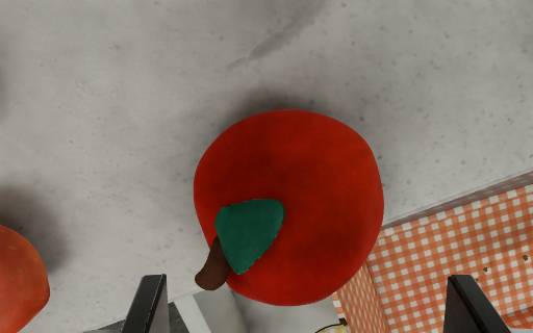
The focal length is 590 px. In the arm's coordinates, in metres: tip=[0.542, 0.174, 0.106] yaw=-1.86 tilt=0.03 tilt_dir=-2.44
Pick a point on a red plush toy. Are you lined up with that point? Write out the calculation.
Red plush toy: at (288, 186)
Spot straight below the gripper: (300, 259)
Gap right in the picture ~ -0.004 m
Gap up in the picture ~ 0.026 m
Picture right, in the arm's axes = (cos(yaw), sin(yaw)) = (cos(-1.86), sin(-1.86)) = (-0.285, -0.958)
Picture up, in the arm's axes = (-sin(yaw), cos(yaw)) = (0.958, -0.285)
Move = gap right * picture right + gap up * picture up = -0.004 * (-0.285, -0.958) + 0.026 * (0.958, -0.285) = (0.026, -0.004) m
Target = tip + move = (0.542, 0.174) + (0.026, -0.004) = (0.568, 0.170) m
Length of the move = sqrt(0.026**2 + (-0.004)**2) = 0.026 m
Lined up (within 0.02 m)? 0.026 >= 0.02, so no
